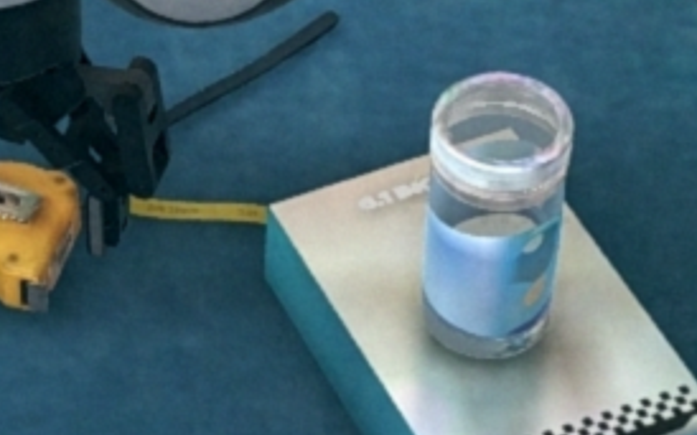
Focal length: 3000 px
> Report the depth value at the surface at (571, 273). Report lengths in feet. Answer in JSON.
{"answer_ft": 4.2}
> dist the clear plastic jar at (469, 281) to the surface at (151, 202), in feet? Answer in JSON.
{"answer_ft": 0.7}
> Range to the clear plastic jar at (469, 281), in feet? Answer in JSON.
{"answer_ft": 4.0}
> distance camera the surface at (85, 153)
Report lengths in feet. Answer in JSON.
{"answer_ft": 4.1}
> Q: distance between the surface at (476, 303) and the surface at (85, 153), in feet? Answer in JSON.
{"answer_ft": 0.6}
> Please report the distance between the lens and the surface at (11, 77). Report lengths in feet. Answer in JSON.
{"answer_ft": 4.0}
